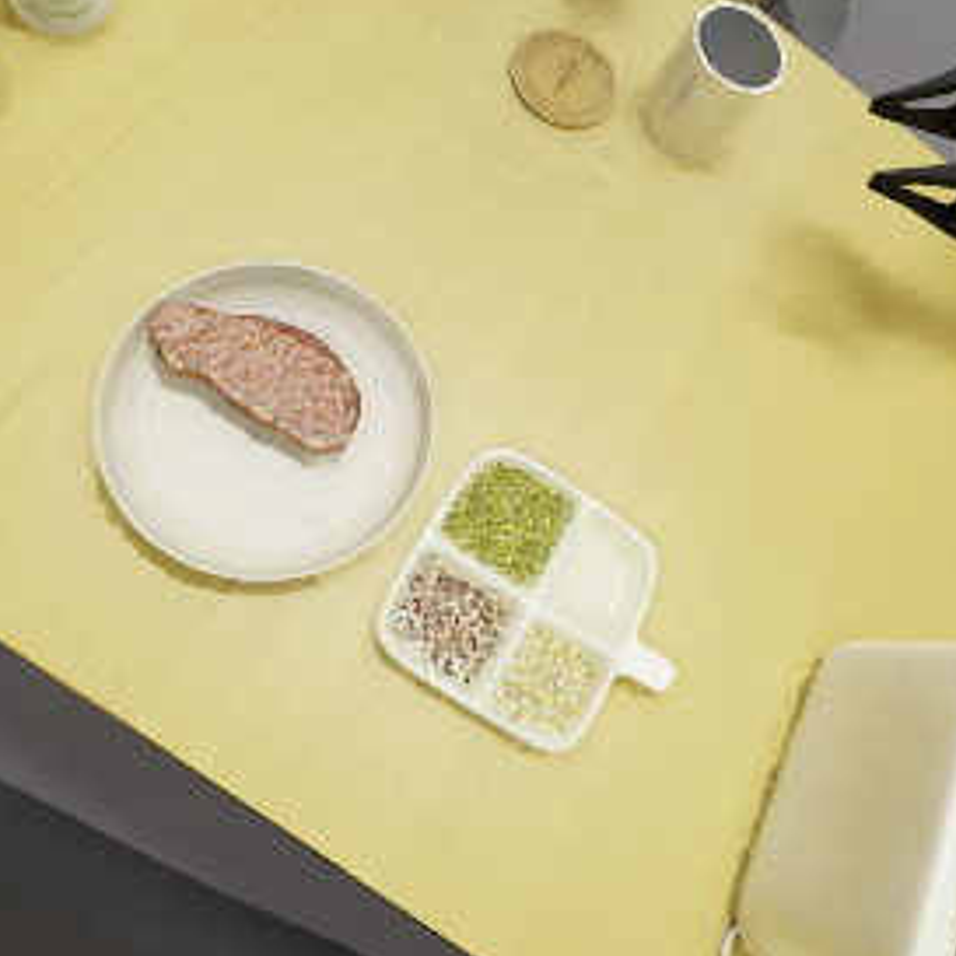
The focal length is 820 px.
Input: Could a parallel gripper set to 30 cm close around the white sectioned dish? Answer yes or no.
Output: Yes.
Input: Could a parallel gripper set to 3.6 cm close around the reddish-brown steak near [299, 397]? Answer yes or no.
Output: No.
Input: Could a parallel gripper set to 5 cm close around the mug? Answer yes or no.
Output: No.
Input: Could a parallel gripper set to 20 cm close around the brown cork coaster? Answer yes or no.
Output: Yes.
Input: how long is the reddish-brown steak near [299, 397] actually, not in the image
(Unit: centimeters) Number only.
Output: 14.0
